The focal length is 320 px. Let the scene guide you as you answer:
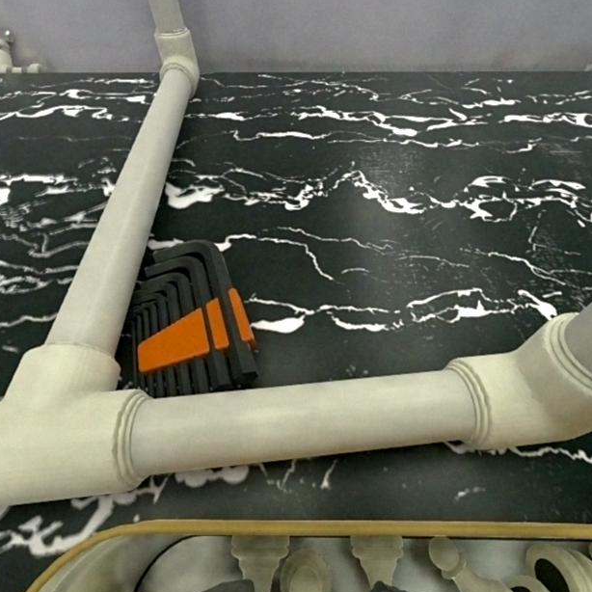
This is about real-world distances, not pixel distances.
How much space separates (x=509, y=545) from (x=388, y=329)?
0.302ft

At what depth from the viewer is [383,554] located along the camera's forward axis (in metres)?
0.09

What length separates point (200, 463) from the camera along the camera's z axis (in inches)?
4.17

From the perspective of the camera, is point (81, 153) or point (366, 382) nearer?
point (366, 382)

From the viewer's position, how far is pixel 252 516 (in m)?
0.12

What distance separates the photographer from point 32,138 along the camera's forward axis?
0.29 m

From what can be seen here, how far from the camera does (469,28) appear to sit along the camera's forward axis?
367mm

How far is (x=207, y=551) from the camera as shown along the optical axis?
0.10 metres

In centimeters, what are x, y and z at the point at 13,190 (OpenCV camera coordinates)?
(-21.1, -7.8, 24.6)

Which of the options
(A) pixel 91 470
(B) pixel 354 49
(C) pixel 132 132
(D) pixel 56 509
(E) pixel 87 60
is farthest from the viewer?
(E) pixel 87 60

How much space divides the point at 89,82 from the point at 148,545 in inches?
18.20

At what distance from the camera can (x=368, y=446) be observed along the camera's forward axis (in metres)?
0.11

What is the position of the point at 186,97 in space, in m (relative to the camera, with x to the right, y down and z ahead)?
(-0.100, -0.181, 0.302)

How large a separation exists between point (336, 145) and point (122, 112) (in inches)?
8.54

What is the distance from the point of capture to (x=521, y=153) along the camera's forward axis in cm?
26.2

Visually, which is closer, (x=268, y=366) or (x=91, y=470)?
(x=91, y=470)

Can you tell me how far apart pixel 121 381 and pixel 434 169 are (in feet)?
0.84
